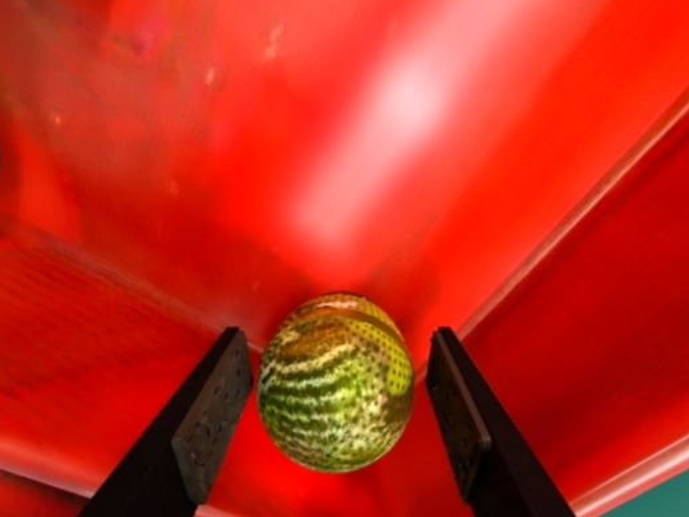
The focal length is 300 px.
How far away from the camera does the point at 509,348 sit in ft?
0.37

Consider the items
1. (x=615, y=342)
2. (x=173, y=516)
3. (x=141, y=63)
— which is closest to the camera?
(x=173, y=516)

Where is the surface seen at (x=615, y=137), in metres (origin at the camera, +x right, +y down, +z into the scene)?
(0.090, -0.038, 0.107)

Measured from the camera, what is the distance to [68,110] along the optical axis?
114 mm

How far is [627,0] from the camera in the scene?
97 mm

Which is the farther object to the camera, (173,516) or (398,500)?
(398,500)

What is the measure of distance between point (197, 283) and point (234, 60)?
82 mm

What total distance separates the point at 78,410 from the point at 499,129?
0.16m

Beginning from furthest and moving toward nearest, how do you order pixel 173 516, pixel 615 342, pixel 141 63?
1. pixel 141 63
2. pixel 615 342
3. pixel 173 516

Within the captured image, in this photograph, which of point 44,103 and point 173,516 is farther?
point 44,103

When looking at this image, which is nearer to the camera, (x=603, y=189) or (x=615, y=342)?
(x=615, y=342)

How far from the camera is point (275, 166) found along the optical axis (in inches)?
4.56

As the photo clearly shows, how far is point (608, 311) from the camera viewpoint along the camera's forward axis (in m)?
0.09

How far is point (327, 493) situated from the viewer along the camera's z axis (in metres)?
0.10

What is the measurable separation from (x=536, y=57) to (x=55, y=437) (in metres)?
0.18

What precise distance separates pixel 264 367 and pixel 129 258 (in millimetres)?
84

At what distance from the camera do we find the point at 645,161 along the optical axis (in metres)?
0.11

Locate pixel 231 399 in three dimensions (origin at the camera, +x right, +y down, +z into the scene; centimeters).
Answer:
(-3.5, 4.5, 8.8)

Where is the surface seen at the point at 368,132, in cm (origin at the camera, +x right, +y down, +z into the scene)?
(0.8, -4.0, 11.1)

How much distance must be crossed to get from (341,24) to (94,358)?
13.5cm

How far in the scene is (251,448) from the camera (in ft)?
0.34

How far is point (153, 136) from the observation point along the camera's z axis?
115mm

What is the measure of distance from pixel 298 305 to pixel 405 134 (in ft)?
0.26
